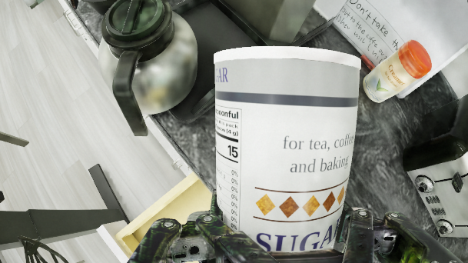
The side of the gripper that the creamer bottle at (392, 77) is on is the right.
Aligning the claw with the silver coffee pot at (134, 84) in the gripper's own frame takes 16.3 cm to the left and 8.4 cm up.
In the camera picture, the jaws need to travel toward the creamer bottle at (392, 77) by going up.
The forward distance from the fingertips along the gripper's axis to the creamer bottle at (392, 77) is 27.5 cm.
